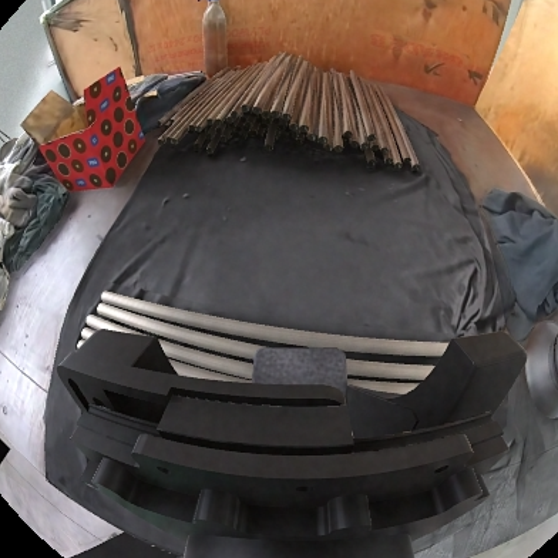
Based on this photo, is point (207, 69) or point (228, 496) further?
point (207, 69)

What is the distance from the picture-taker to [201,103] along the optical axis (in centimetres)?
39.1

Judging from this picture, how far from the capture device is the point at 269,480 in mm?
26

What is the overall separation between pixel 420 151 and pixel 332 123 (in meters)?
0.161

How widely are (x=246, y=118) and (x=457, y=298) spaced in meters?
0.380

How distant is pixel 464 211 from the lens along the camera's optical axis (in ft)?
0.925

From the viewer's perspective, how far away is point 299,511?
0.101 ft

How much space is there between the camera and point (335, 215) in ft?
0.931

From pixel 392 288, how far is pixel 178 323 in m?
0.208

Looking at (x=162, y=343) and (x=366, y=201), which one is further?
(x=366, y=201)

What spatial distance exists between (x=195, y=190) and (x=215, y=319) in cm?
19.0

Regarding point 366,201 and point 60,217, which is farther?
point 60,217

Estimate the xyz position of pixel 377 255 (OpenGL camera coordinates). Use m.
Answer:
(0.103, 0.024, -0.255)

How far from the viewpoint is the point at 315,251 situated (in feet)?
0.859

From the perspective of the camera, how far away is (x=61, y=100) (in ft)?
0.893

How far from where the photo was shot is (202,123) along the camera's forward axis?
1.119 ft

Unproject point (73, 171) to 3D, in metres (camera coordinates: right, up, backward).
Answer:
(-0.351, 0.171, -0.314)
